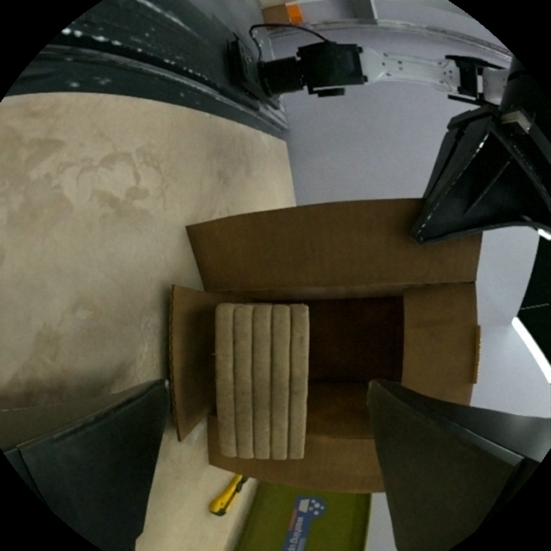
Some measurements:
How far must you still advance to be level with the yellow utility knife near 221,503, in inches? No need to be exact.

For the fingertips to be even with the yellow utility knife near 221,503, the arm must advance 3 inches.

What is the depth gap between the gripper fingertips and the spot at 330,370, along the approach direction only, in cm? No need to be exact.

The fingertips would draw level with the spot at 330,370 after a forward move of 18 centimeters.

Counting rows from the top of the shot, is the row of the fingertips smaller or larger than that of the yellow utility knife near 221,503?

The row number is smaller for the fingertips.

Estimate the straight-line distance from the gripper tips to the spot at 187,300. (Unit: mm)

From the end effector fingertips to the spot at 187,300 it is 91 millimeters.

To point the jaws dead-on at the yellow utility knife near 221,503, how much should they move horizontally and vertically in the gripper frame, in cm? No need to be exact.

The in-plane displacement from the gripper axis to the yellow utility knife near 221,503 amounts to 5 centimeters left and 16 centimeters down.

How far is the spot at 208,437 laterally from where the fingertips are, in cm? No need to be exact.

The sideways correction needed to align the end effector with the spot at 208,437 is 5 centimeters left.

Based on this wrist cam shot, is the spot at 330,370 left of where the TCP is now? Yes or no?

No.

